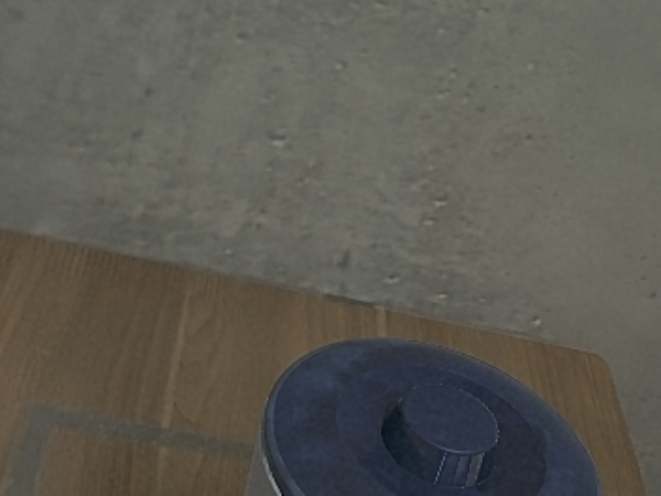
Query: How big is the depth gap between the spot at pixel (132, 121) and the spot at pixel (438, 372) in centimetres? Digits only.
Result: 42.4
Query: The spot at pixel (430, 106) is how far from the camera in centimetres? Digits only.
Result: 99.8
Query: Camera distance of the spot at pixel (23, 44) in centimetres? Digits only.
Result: 96.9
